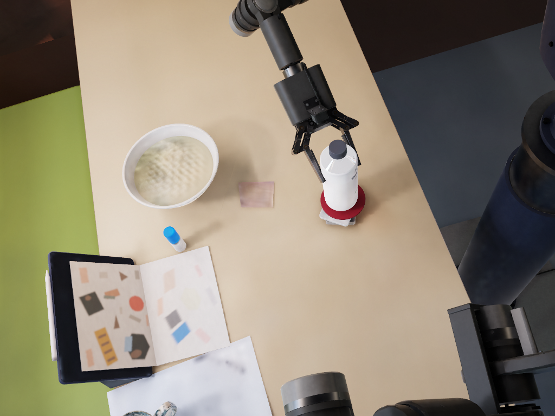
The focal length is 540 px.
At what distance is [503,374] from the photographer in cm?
62.5

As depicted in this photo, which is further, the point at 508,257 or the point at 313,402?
the point at 508,257

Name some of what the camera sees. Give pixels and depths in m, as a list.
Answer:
- flat pink rectangle (264, 198): 1.167 m
- white water bottle (338, 178): 0.956 m
- white bowl (157, 181): 1.134 m
- open booklet (121, 309): 1.052 m
- black tablet (64, 343): 0.945 m
- white stylus (51, 329): 0.944 m

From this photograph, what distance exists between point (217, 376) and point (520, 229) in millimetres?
669

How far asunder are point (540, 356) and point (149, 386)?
2.302 feet

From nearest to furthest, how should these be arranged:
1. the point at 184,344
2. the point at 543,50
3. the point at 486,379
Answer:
the point at 486,379, the point at 543,50, the point at 184,344

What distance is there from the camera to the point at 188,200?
3.538ft

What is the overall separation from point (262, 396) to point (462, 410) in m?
0.516

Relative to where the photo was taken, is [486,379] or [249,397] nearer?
[486,379]

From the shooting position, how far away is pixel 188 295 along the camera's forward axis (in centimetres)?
109.1

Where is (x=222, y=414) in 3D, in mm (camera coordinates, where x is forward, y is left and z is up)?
(983, 100, -375)

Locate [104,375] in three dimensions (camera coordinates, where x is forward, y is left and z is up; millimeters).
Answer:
(963, 308, -298)

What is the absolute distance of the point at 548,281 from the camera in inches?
66.67

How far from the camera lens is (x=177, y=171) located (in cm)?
113.3

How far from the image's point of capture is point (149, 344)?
105.0 cm

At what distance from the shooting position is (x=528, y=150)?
0.916m

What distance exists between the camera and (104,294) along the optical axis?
104.5cm

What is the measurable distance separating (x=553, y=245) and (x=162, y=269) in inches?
32.20
